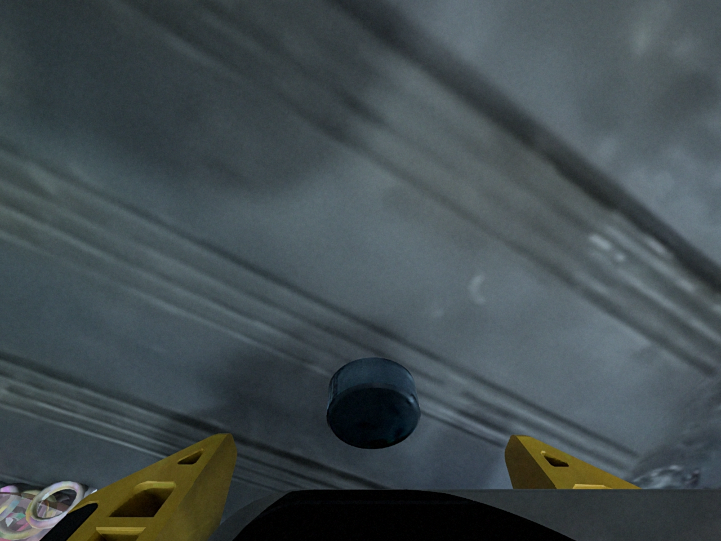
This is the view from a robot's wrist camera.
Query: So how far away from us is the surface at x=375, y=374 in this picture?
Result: 0.114 m
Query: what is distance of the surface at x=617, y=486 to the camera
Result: 0.082 m
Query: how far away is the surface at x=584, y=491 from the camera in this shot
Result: 0.014 m
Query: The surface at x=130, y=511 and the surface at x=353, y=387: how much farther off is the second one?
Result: 0.030 m
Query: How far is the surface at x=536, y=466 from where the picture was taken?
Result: 0.090 m
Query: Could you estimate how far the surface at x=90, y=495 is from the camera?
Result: 0.079 m
